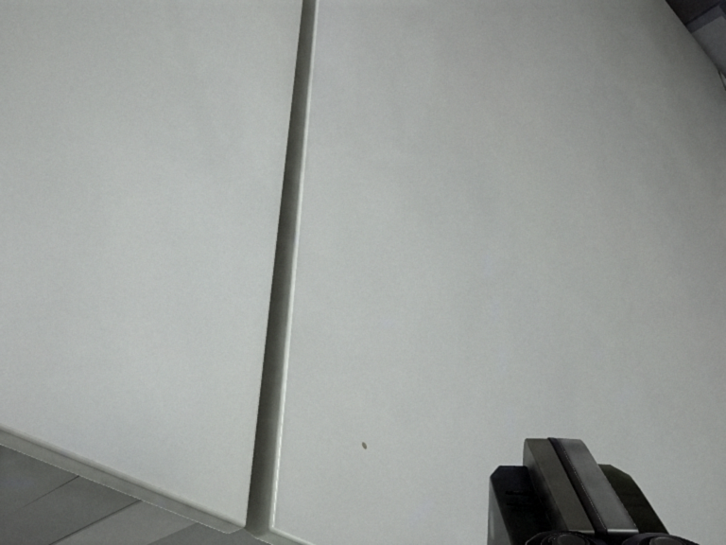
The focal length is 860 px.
Looking at this photo, what's the depth of the spot at x=412, y=267?
(A) 278 mm (B) 87 mm (C) 49 mm (D) 156 mm
Answer:
A
The spot at x=493, y=102 closer than 200 mm to the lens?
(A) No (B) Yes
Answer:
A
Tell me which of the spot at x=440, y=263 and the spot at x=220, y=364 is more distant from the lens.
(A) the spot at x=220, y=364 (B) the spot at x=440, y=263
Answer:
B
Q: distance between the spot at x=220, y=364 and the spot at x=710, y=87?
(A) 535 mm (B) 819 mm (C) 350 mm
Answer:
B
what is distance of the spot at x=666, y=268 to the camera
(A) 489 mm (B) 101 mm (C) 222 mm (D) 46 mm
Answer:
A
If I'm looking through this camera, how far away is the spot at x=710, y=87?
(A) 437 mm (B) 888 mm (C) 1805 mm (D) 215 mm
Answer:
B
